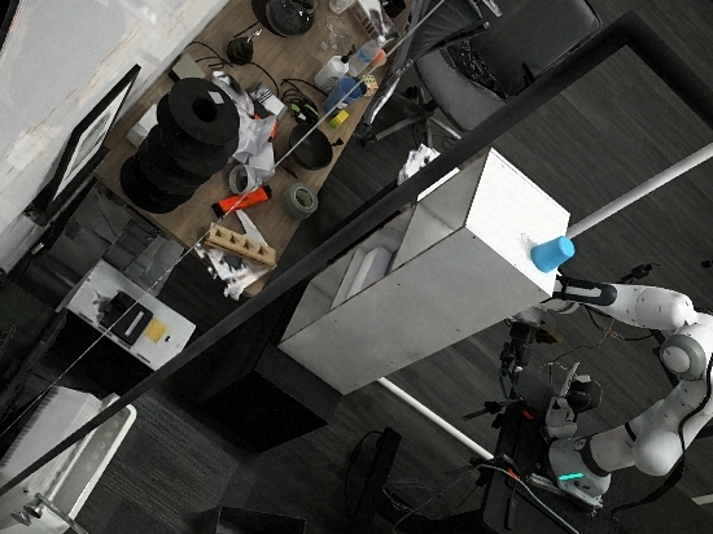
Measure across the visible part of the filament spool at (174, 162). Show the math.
Real size ≈ 18.6 cm
Opposite edges: (147, 139), (200, 185)
Size in the image = √((200 − 147)² + (185 − 139)²) = 70 px
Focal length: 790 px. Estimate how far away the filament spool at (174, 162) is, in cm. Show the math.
Depth = focal length × real size ÷ size in the image = 790 × 18.6 ÷ 70 = 209.9 cm
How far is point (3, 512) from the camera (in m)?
2.301
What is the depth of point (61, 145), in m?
1.668
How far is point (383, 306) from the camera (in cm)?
224.6
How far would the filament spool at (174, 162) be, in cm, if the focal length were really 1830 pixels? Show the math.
Depth = focal length × real size ÷ size in the image = 1830 × 18.6 ÷ 70 = 486.3 cm
